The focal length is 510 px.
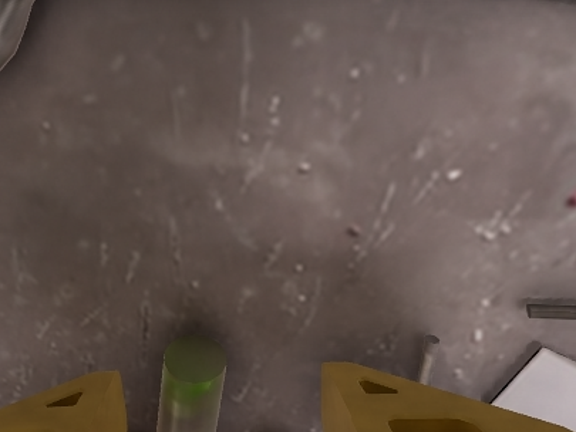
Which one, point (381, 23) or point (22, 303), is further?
point (22, 303)

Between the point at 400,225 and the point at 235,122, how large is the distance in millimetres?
32

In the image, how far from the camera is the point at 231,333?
0.325 feet

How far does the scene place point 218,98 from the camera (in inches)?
3.07

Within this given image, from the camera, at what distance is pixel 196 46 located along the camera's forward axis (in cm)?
7.4

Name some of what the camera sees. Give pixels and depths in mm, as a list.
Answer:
- small tube (198, 370): 90 mm

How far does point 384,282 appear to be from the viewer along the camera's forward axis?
0.307 feet

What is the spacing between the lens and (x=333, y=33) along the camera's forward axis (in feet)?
0.243

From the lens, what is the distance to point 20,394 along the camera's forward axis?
10.7cm

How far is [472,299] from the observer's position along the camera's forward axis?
0.313ft

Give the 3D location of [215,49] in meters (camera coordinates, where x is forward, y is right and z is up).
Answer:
(0.074, -0.011, 0.026)

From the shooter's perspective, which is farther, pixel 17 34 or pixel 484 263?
pixel 484 263

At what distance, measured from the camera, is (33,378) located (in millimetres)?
105

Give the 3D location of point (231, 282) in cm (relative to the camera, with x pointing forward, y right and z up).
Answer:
(9.4, -1.1, -1.2)

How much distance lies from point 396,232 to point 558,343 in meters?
0.035

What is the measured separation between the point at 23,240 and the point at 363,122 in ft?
0.212

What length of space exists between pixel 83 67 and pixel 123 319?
0.162ft
